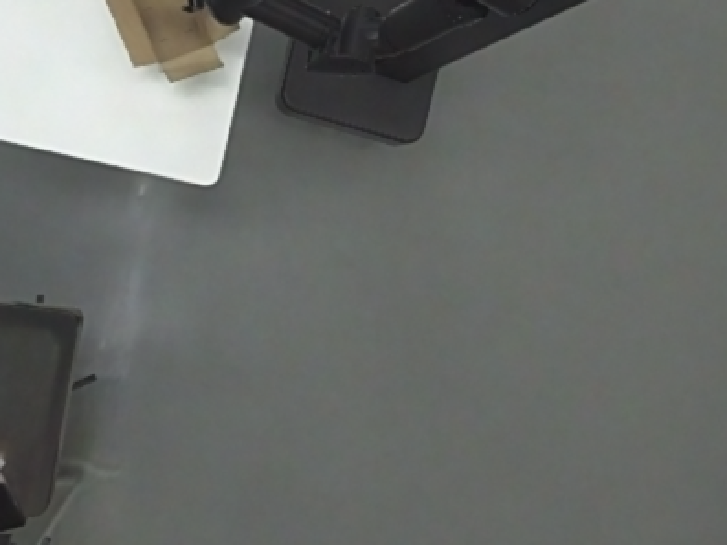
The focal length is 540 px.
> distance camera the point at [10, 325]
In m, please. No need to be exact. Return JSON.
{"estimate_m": 1.2}
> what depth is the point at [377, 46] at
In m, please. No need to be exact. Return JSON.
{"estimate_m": 1.0}
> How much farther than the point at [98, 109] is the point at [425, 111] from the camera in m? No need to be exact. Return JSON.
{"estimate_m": 0.9}
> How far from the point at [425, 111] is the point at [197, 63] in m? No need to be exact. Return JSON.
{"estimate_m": 1.1}
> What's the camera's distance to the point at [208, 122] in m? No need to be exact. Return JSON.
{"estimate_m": 1.3}
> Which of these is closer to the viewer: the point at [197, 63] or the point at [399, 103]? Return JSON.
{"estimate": "point at [197, 63]"}
